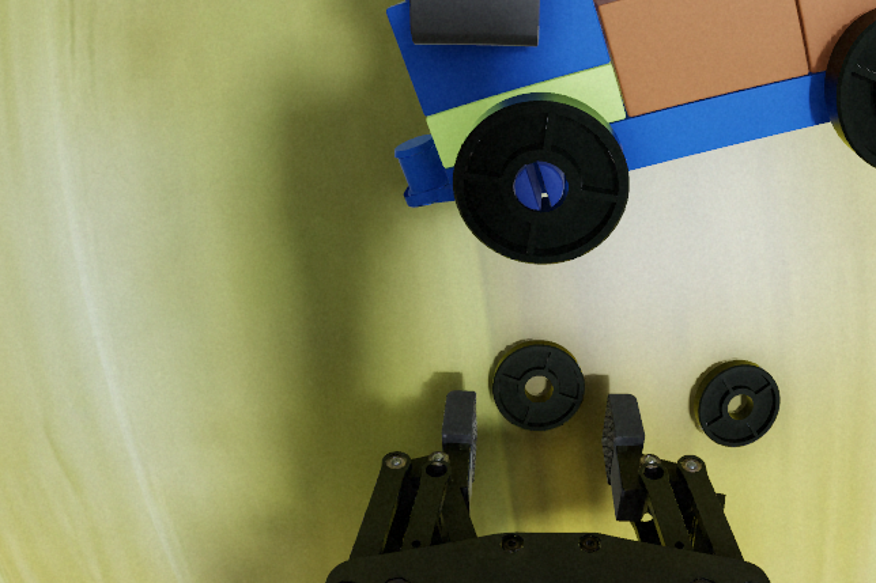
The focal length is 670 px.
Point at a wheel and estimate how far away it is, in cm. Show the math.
Position in the image: (512, 404)
Endpoints: (492, 385), (584, 385)
Size in pixels = 584 - 492 = 92 px
Actual size ~ 2.7 cm
Distance = focal length * actual size / size in pixels = 670 * 2.7 / 92 = 19.7 cm
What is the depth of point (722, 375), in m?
0.190
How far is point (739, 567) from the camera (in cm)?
12.3
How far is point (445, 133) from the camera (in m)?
0.104
